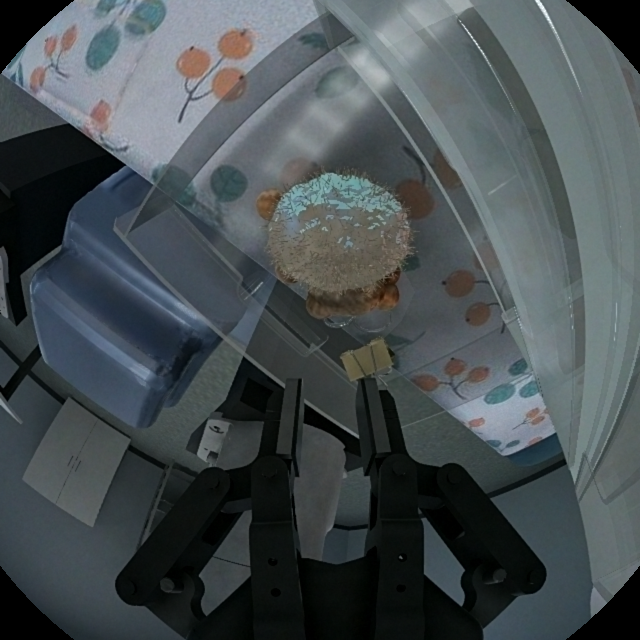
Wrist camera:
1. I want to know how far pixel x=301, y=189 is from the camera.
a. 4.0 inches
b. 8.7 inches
a. 4.0 inches
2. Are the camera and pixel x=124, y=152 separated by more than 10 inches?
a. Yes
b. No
b. No
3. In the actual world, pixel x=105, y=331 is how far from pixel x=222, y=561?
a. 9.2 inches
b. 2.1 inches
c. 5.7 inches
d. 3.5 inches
a. 9.2 inches
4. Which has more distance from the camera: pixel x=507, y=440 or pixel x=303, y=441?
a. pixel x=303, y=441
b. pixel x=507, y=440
b. pixel x=507, y=440
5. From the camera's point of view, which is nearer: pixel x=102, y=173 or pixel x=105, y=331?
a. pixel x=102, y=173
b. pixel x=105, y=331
b. pixel x=105, y=331
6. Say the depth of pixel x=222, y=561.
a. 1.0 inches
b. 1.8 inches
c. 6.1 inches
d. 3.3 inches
c. 6.1 inches
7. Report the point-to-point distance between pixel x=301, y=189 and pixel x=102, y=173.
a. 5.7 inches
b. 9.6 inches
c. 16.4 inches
c. 16.4 inches
